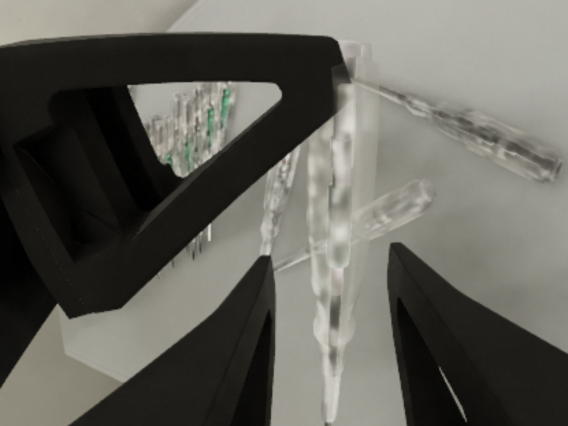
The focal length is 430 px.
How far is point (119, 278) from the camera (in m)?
0.09
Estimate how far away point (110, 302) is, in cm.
9.1
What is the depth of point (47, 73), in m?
0.07
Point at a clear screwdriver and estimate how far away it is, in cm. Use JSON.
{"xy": [541, 156], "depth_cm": 16.2}
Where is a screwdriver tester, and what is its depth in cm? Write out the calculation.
Location: (342, 259)
Opposite edges: (308, 240), (369, 244)
Apparent size = √((369 - 308)² + (244 - 240)²) = 61 px
Actual size ≈ 1.6 cm
Depth = focal length × actual size / apparent size = 430 × 1.6 / 61 = 11.3 cm
